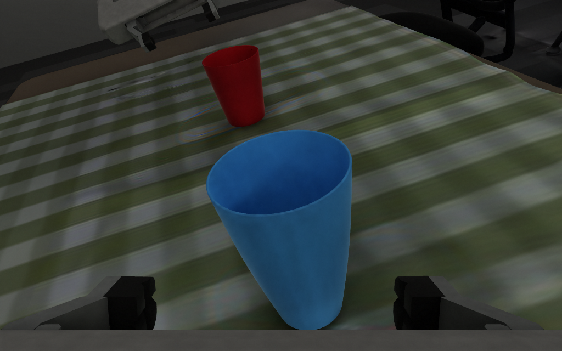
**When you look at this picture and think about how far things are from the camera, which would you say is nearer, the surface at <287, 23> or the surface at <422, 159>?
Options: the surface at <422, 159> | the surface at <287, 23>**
the surface at <422, 159>

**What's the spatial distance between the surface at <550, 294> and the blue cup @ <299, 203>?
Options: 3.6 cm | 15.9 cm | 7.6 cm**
15.9 cm

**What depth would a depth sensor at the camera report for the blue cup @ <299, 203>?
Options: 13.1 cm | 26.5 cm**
26.5 cm

